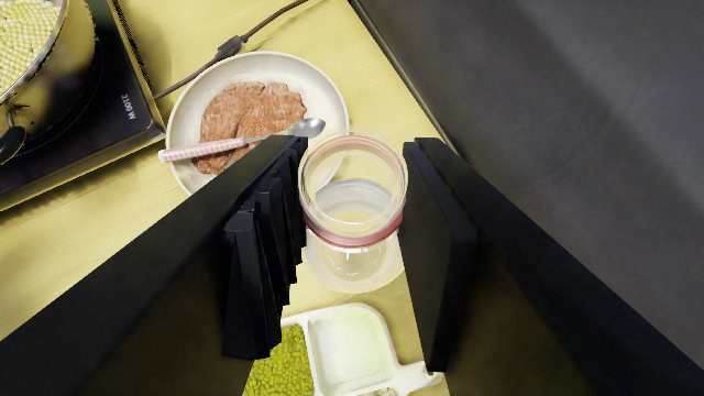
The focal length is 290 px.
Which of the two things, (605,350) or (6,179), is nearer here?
(605,350)

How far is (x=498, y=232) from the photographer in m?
0.034

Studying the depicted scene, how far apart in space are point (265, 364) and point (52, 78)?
1.115ft

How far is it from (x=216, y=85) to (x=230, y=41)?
0.057 meters

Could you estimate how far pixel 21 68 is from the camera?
33.0 cm

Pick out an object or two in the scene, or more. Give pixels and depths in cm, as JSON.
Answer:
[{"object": "red brown meat slice", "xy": [273, 119], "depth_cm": 35.4}, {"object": "clear bottle", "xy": [359, 191], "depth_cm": 19.7}, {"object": "white divided dish", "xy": [365, 354], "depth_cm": 30.4}, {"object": "silver steel pot", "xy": [48, 85], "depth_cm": 26.8}, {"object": "dark power cord", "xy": [240, 42], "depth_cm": 36.7}]

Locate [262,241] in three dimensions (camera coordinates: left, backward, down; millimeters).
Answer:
(14, -45, 7)

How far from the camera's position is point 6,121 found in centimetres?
25.8

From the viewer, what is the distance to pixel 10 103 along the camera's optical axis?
251mm

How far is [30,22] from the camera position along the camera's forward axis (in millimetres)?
346

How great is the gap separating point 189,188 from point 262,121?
0.113 metres

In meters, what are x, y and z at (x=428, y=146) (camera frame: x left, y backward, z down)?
(-0.018, -0.068, -0.012)

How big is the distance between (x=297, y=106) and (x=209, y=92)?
0.383 feet

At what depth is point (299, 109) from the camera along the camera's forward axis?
0.360m

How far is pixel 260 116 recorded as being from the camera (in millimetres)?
351

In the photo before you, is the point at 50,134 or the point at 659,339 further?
the point at 50,134

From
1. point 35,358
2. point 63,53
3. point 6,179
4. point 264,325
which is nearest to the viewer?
point 35,358

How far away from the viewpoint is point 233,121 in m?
0.358
